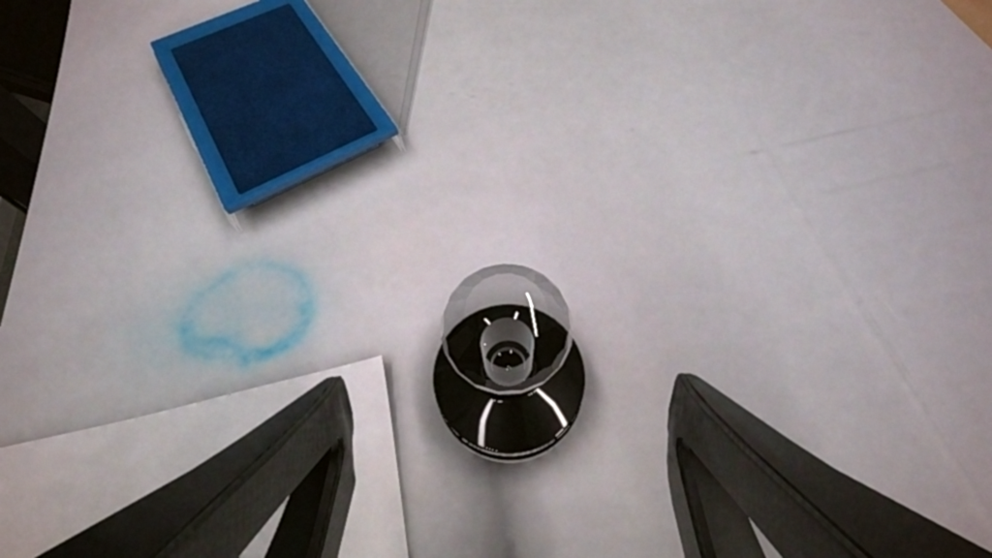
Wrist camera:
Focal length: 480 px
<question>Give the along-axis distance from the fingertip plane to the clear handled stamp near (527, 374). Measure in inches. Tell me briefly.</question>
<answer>About 0.6 inches.</answer>
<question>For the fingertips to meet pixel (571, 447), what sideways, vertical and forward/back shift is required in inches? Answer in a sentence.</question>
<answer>I'd say 1.0 inches right, 2.7 inches down and 1.8 inches forward.</answer>
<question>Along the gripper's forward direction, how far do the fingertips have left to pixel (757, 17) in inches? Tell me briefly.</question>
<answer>Roughly 9.5 inches ahead of the tips.</answer>
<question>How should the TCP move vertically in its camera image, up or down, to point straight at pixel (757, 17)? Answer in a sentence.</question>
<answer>Shift up, then it points at pixel (757, 17).</answer>
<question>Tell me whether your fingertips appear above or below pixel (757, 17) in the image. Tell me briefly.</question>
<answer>In the image, the fingertips are below pixel (757, 17).</answer>
